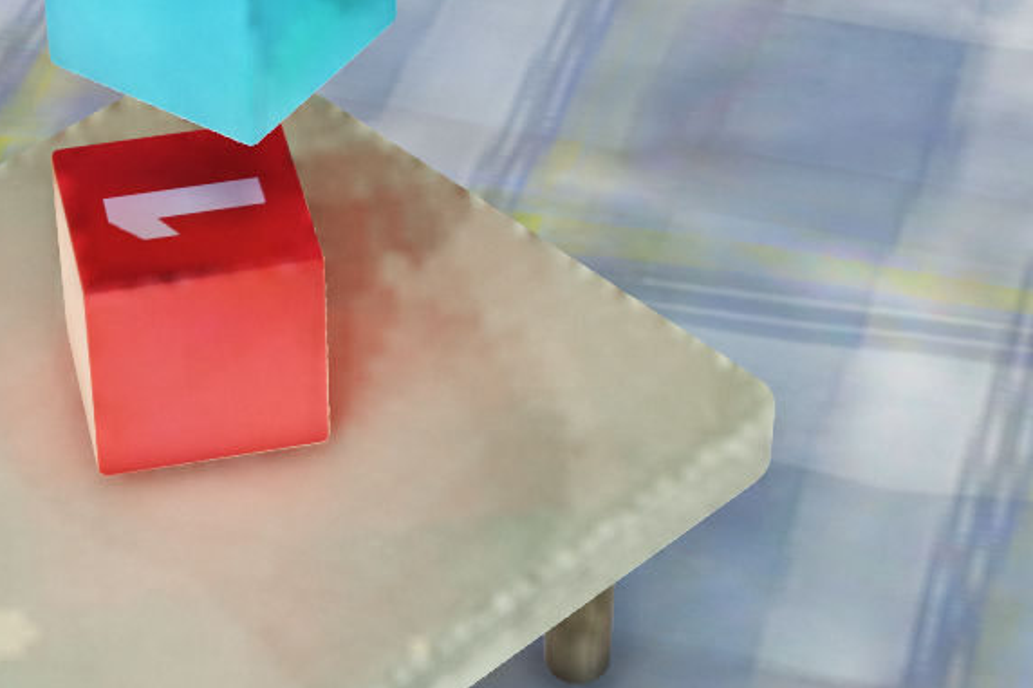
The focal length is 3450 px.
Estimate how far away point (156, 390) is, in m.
0.423
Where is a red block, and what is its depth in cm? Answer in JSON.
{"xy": [239, 307], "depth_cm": 41.8}
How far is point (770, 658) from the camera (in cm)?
47.5
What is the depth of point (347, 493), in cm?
43.0
